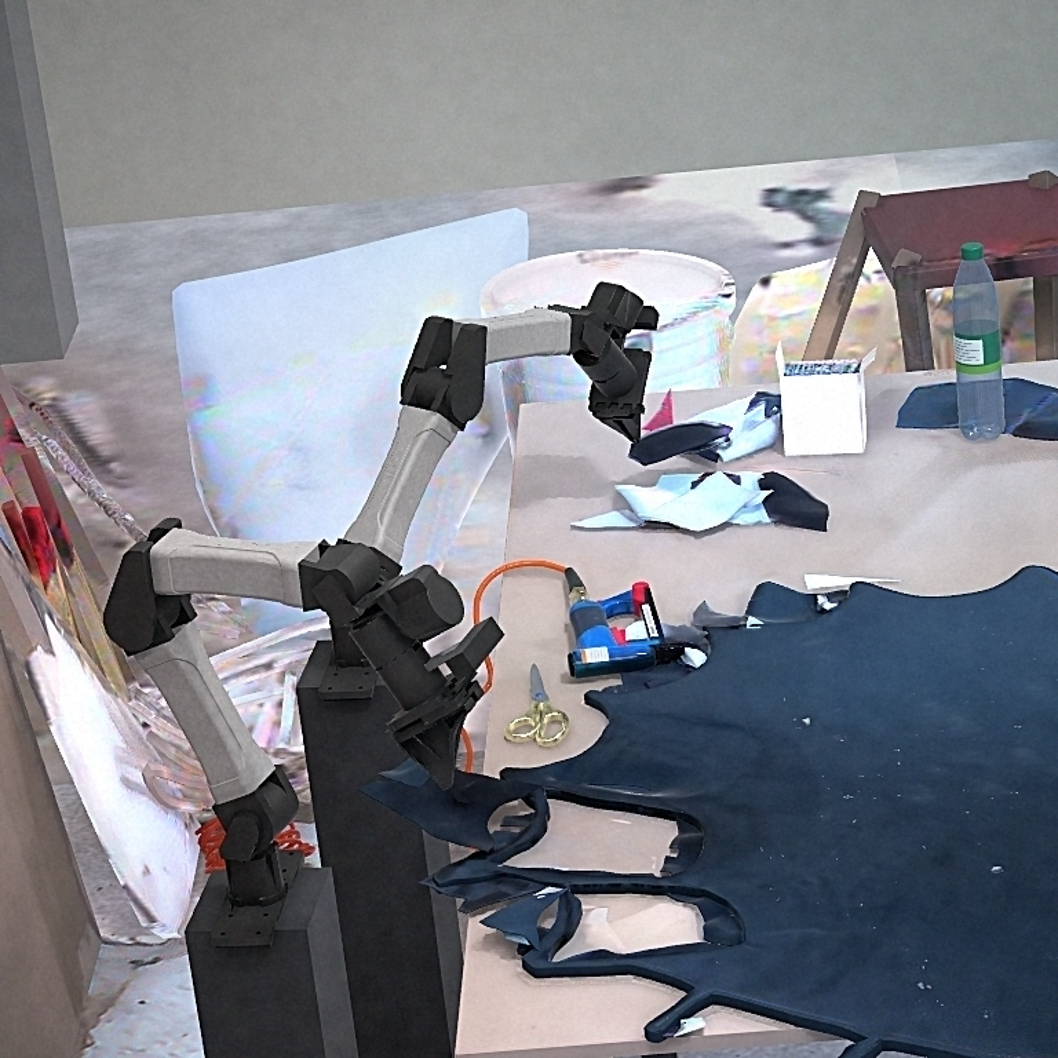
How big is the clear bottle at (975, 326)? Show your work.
Actual size ~ 25.7 cm
Opposite edges: (972, 260), (982, 437)
Size in pixels = sqrt((982 - 972)**2 + (437 - 260)**2) = 177 px
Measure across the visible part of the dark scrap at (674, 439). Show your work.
Actual size ~ 14.3 cm
Opposite edges: (628, 455), (721, 424)
Size in pixels = sqrt((721 - 628)**2 + (455 - 424)**2) = 98 px
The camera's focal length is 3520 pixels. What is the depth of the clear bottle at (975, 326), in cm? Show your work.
Depth = focal length * actual size / size in pixels = 3520 * 25.7 / 177 = 511.1 cm
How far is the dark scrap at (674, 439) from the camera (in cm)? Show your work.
Depth = focal length * actual size / size in pixels = 3520 * 14.3 / 98 = 513.6 cm
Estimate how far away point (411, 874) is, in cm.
455.5
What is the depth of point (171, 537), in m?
3.812
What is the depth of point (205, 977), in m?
3.938
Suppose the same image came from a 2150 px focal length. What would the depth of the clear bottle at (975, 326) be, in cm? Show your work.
Depth = focal length * actual size / size in pixels = 2150 * 25.7 / 177 = 312.2 cm
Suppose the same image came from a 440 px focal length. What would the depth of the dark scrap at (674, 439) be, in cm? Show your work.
Depth = focal length * actual size / size in pixels = 440 * 14.3 / 98 = 64.2 cm
